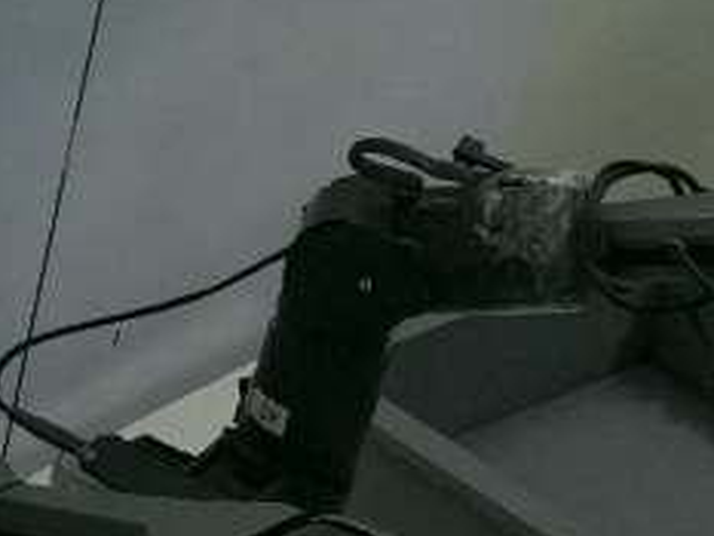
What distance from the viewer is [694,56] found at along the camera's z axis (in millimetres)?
5016

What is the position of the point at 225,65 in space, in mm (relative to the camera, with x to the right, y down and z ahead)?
(-62, -96, 4428)

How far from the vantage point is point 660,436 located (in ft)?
14.926

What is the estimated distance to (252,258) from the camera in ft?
14.890

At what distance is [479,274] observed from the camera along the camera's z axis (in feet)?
13.465

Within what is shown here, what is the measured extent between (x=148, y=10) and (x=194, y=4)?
0.040m

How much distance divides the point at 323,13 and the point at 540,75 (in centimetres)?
41.0

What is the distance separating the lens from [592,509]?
14.685 ft

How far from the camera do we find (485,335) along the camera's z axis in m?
4.485

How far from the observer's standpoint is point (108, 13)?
169.80 inches

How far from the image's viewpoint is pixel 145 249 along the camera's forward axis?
4.445 m

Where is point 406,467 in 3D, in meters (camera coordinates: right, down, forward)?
(0.023, 0.093, 4.369)

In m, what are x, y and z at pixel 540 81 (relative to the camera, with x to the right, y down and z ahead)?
(0.096, -0.097, 4.882)

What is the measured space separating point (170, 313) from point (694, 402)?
27.4cm

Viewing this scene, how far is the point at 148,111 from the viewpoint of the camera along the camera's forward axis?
4386 mm
